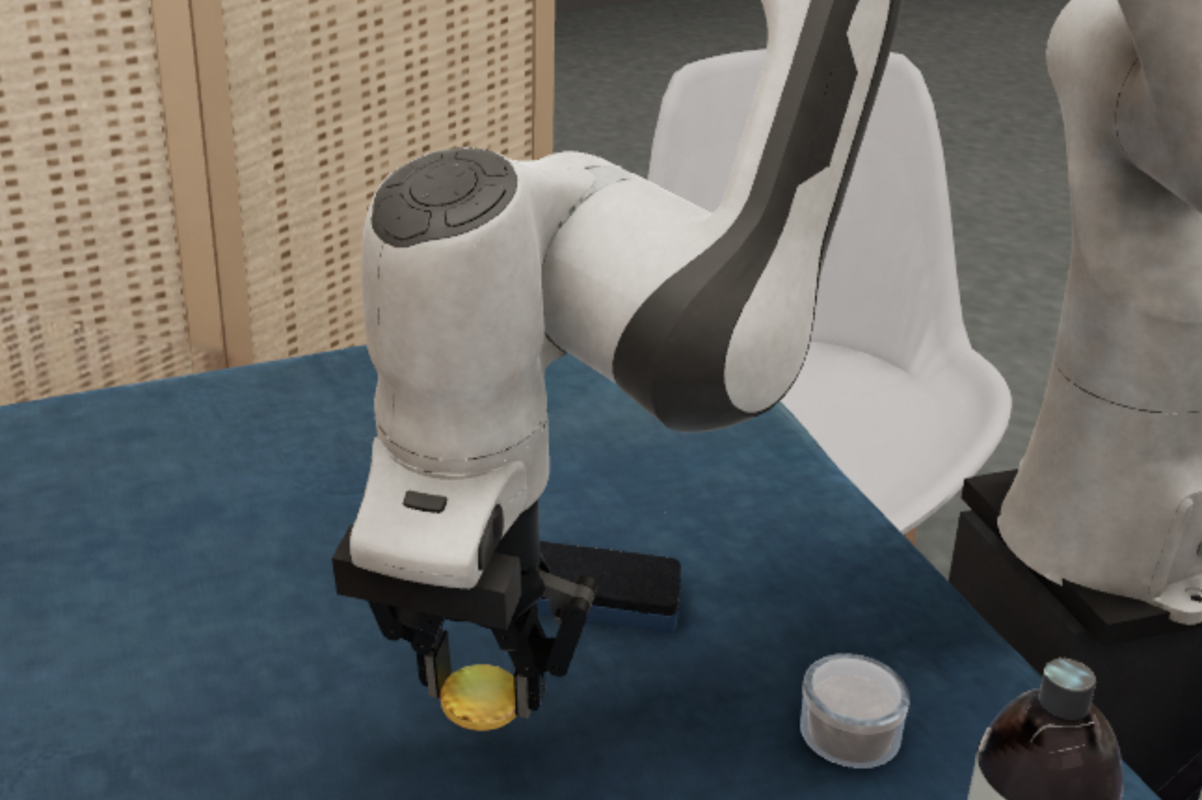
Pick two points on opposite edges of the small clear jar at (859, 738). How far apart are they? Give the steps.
Physical size ~ 5.8 cm
Edge pixels: (800, 727), (900, 747)
Apparent size = sqrt((900 - 800)**2 + (747 - 727)**2) = 102 px
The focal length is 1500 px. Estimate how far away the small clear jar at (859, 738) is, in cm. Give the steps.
Depth = focal length * physical size / apparent size = 1500 * 5.8 / 102 = 85.3 cm
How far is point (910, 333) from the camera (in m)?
1.870
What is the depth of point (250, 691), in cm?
96.7
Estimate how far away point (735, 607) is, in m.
1.025
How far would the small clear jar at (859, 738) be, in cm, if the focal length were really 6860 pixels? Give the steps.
Depth = focal length * physical size / apparent size = 6860 * 5.8 / 102 = 390.1 cm
